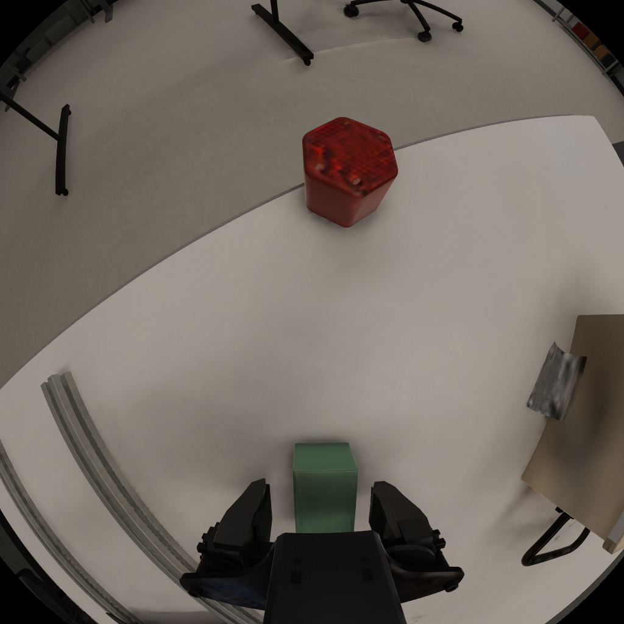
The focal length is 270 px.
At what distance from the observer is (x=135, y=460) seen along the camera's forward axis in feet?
0.448

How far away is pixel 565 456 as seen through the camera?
0.107m

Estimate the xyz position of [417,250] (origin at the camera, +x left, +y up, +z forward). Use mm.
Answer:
(-58, 34, 141)

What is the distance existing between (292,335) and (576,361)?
0.665ft

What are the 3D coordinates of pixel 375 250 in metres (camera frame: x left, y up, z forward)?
(-0.034, 0.033, 0.141)

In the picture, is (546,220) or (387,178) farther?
(546,220)

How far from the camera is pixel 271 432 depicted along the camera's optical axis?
13.8 centimetres

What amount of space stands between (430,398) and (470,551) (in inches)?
6.32

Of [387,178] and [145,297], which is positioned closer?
[387,178]

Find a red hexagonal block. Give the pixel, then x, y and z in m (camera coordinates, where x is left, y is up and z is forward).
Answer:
(355,163), at (-0.018, 0.061, 0.100)

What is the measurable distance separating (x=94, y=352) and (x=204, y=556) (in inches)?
5.50

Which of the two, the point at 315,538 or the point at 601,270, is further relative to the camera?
the point at 601,270

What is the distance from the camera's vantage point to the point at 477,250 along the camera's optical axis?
0.463 feet

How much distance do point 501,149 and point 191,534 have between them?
1.179 ft

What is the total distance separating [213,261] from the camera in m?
0.140

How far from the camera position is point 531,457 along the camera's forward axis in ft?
0.451

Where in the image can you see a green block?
(330,471)

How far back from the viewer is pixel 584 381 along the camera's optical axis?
0.384 ft

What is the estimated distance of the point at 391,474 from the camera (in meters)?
0.137
